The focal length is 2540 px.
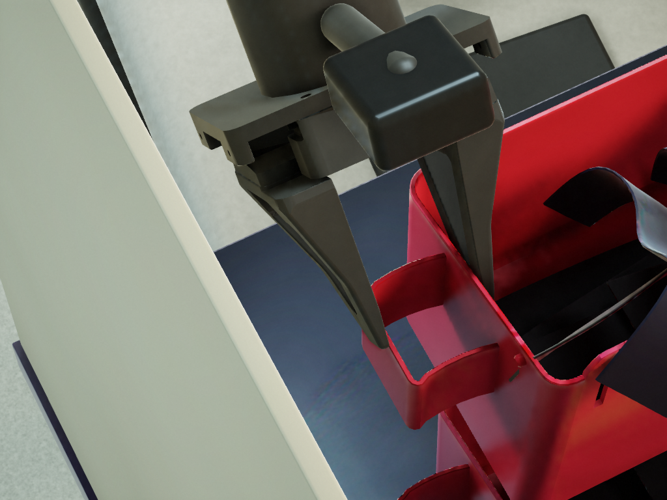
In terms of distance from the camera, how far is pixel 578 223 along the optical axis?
1063 millimetres

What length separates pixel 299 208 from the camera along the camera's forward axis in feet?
2.845

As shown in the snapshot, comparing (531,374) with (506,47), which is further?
(506,47)

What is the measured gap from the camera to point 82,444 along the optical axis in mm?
1131

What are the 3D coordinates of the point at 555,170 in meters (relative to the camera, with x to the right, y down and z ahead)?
(0.088, -0.032, 1.008)

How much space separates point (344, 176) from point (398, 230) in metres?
0.620

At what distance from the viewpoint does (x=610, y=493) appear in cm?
110.7

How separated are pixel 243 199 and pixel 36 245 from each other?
0.958m

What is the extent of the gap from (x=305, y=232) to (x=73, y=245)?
0.116 m

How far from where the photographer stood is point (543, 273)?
1.054 metres

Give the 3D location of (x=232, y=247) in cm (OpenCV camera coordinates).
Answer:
(-5.0, -0.1, 125.2)

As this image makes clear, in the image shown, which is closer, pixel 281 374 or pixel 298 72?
pixel 298 72

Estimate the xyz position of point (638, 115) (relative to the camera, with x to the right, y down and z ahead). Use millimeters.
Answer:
(120, -53, 1001)

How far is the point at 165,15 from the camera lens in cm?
193.7

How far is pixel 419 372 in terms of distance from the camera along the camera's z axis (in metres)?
1.220

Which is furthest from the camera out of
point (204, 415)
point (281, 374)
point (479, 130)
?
point (281, 374)

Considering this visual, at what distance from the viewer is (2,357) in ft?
6.688

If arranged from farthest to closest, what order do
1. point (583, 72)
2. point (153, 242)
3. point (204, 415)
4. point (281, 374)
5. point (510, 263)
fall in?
point (583, 72)
point (281, 374)
point (510, 263)
point (204, 415)
point (153, 242)

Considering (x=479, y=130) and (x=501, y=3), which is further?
(x=501, y=3)

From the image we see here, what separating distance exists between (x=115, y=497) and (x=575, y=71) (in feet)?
2.945

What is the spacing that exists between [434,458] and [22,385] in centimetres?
87.8

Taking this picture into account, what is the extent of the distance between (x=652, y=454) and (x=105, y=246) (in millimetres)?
376

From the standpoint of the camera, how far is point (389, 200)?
126.2 centimetres
